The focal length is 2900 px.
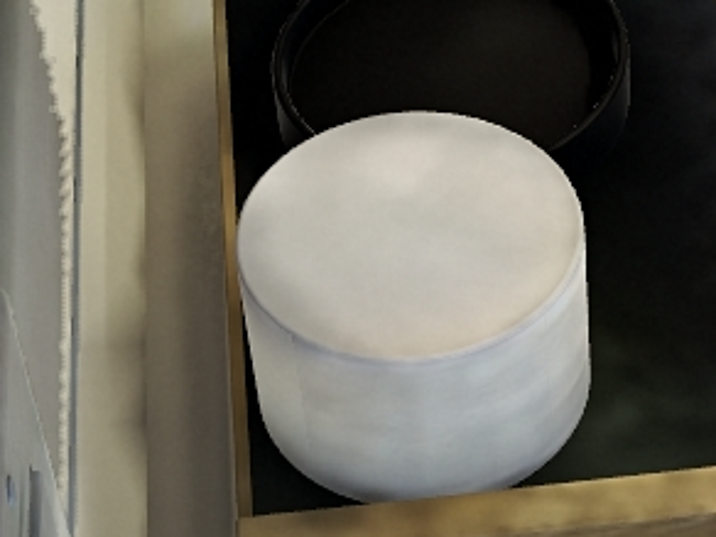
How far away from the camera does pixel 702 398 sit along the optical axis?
55.2 centimetres

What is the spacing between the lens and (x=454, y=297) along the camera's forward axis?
519mm

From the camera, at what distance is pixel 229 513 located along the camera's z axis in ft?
2.18

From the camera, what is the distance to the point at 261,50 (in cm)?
63.1

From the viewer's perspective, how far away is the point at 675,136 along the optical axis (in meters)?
0.60

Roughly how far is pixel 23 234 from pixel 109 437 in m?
0.10

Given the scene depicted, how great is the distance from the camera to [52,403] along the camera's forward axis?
53.1 centimetres

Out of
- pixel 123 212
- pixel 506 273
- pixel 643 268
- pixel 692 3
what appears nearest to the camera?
pixel 506 273

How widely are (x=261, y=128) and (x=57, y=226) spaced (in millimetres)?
67

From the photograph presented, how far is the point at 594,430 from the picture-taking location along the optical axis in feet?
1.80

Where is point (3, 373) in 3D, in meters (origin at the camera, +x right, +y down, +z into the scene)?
(-0.050, 0.015, 0.411)

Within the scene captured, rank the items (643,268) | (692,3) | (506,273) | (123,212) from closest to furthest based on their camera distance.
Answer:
(506,273) → (643,268) → (692,3) → (123,212)

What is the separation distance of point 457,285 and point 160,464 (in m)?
0.17

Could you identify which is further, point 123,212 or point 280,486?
point 123,212

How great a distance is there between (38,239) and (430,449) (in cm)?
8.2

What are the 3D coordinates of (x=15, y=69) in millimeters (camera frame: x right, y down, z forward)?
(-62, -36, 527)

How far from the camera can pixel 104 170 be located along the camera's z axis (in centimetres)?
65.3

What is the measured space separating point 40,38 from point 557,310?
120 mm

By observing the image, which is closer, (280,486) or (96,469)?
(280,486)

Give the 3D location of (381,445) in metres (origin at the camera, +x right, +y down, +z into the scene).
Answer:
(0.004, 0.032, 0.528)

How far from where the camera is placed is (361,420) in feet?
1.72

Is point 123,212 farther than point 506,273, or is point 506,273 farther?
point 123,212

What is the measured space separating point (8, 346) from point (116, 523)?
0.20m
